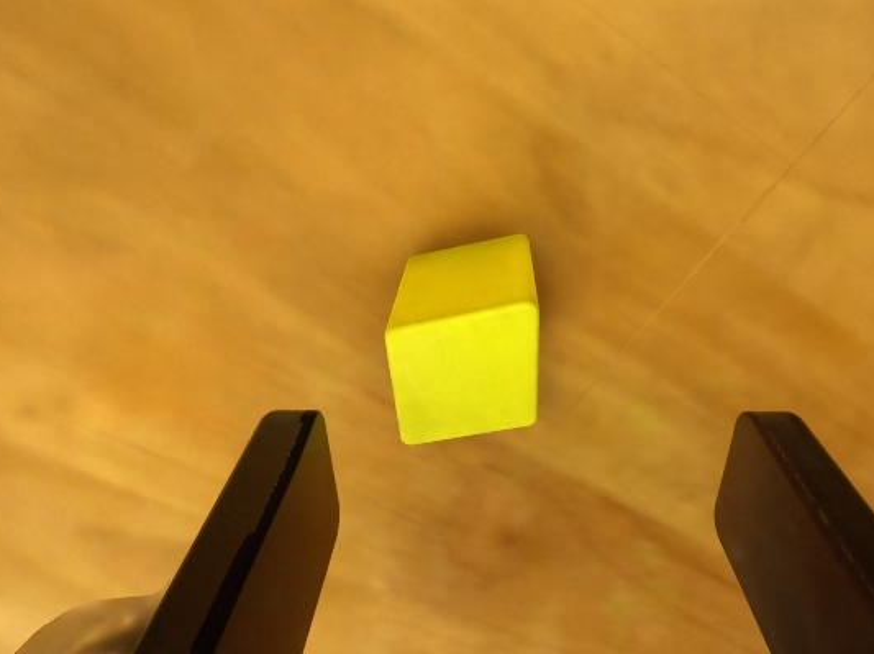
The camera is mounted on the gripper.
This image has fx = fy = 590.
**I need to point straight at the yellow block seen at 491,328. How much left/right, how much up/down?**
Left: 0.5 centimetres, up: 0.4 centimetres.

**Ignoring left-right and up-down, how far ahead of the fingers along the tool axis is the yellow block seen at 491,328?
A. 1.4 centimetres
B. 9.6 centimetres
C. 5.1 centimetres
D. 2.7 centimetres**
D

**Left or right of the claw is point 233,246?
A. left
B. right**
A

**in gripper-cam coordinates, is point 86,105 an up move or a down move?
A. down
B. up**
B

**Is point 86,105 located on the left relative to the gripper in this image?
A. No
B. Yes**
B

**From the fingertips, how far forward (along the gripper axis) is point 86,105?
A. 18.1 centimetres
B. 10.7 centimetres
C. 6.3 centimetres
D. 3.7 centimetres**
C

